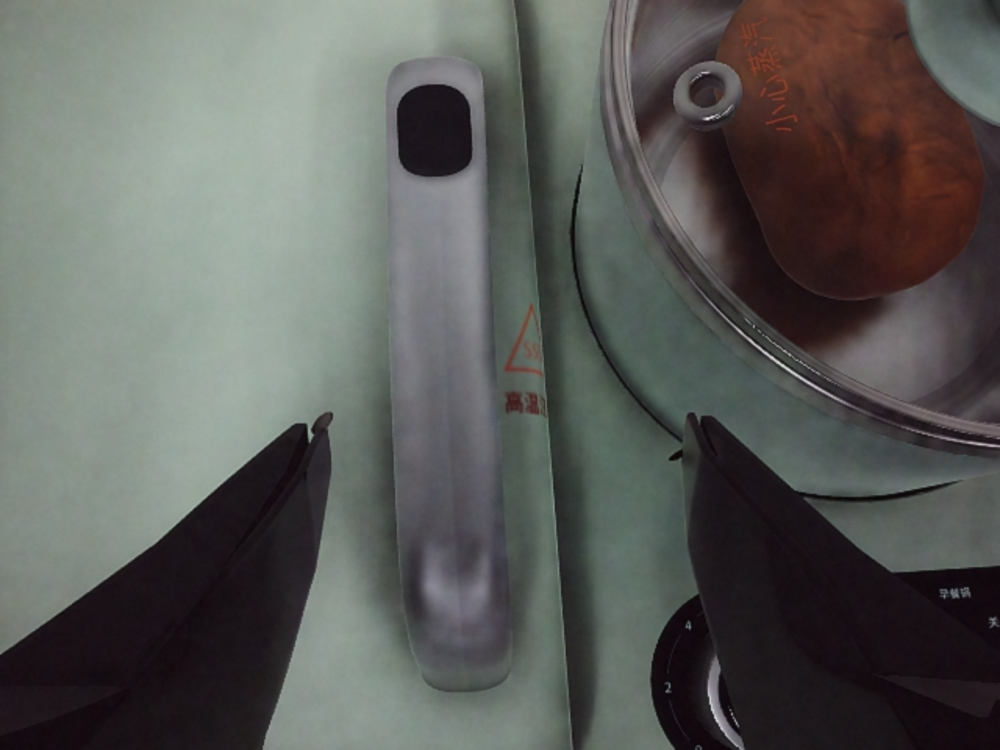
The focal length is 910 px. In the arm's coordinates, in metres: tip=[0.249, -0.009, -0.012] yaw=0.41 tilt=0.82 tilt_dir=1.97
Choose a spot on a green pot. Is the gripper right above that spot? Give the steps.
Green pot: at (791, 422)
Spot straight below the gripper: (500, 493)
Gap right in the picture: about 0.061 m
Gap up in the picture: about 0.016 m
Picture right, in the arm's axes = (cos(yaw), sin(yaw)) = (cos(0.41), sin(0.41)) = (0.917, 0.399)
Picture up, in the arm's axes = (-sin(yaw), cos(yaw)) = (-0.399, 0.917)
Move = gap right * picture right + gap up * picture up = 0.061 * (0.917, 0.399) + 0.016 * (-0.399, 0.917) = (0.050, 0.039) m
Target = tip + move = (0.249, -0.009) + (0.050, 0.039) = (0.299, 0.030) m
Length of the move = sqrt(0.050^2 + 0.039^2) = 0.063 m
Lined up (within 0.02 m)? 0.063 >= 0.02, so no
